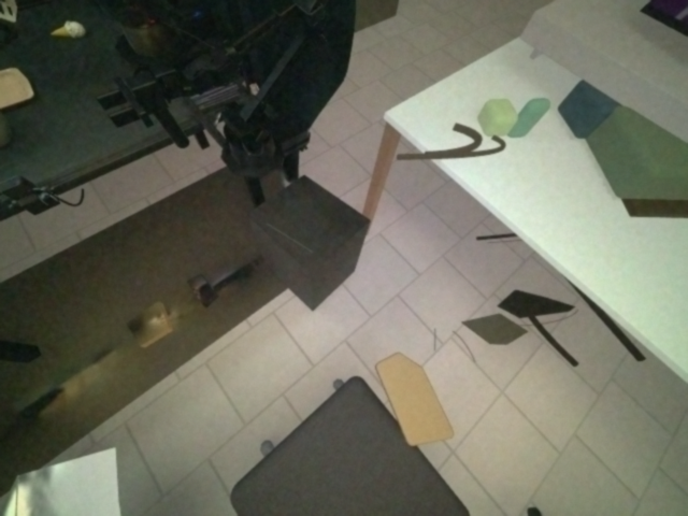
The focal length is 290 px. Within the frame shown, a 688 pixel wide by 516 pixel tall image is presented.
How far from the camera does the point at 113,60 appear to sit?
877mm

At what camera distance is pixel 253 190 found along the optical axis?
1.328 m

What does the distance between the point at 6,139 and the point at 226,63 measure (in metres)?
0.659

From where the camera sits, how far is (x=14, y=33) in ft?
2.346

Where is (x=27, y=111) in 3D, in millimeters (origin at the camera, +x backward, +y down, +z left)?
(-771, -388, 838)

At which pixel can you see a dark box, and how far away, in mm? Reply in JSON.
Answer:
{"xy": [324, 252], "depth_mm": 958}

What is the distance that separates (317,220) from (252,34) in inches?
21.69

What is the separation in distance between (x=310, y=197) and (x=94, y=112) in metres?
0.634

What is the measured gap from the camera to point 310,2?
1.737ft

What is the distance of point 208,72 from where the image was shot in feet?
1.688

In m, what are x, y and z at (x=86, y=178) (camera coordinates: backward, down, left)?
(-0.721, -0.196, 0.637)

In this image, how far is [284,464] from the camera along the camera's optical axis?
76.7 cm

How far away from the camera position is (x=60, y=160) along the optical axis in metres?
0.717

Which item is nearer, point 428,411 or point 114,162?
point 428,411

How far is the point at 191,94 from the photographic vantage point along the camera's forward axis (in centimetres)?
51.9

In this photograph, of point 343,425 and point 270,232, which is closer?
point 343,425

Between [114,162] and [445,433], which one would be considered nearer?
[445,433]

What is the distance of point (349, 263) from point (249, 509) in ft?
2.791
